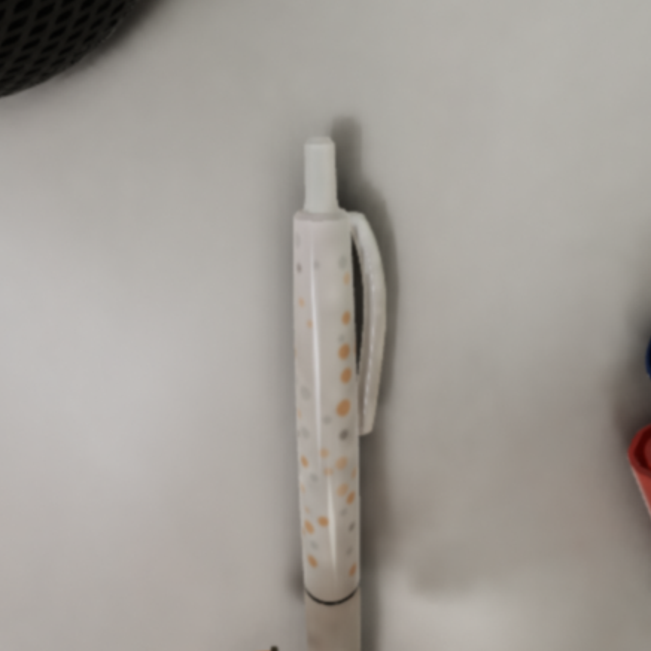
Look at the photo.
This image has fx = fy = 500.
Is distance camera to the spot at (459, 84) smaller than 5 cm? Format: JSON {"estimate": false}
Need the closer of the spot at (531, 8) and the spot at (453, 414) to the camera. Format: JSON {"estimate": "spot at (531, 8)"}
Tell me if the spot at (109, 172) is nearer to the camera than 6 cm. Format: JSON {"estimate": false}
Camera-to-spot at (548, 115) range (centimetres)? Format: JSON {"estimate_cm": 7.9}
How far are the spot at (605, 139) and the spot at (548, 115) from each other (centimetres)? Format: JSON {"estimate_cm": 1.1}
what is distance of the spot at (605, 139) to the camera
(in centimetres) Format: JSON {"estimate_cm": 8.0}
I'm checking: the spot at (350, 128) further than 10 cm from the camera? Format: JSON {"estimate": false}
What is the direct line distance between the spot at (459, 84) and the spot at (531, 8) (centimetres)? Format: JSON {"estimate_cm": 1.7}
